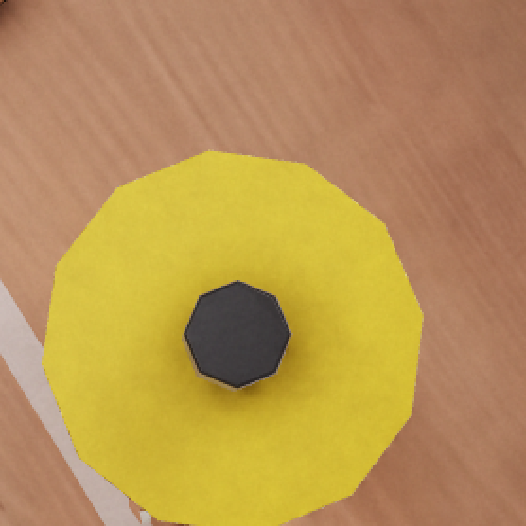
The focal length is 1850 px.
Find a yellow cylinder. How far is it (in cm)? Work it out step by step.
Pixel: (210, 294)
Edges: (49, 317), (417, 366)
Size in the image = √((417 - 49)² + (366 - 317)²) = 371 px
Physical size ≈ 7.8 cm
Depth = focal length · physical size / size in the image = 1850 · 7.8 / 371 = 38.9 cm
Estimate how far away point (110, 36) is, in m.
0.573
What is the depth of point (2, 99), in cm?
56.9
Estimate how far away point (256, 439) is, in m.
0.383
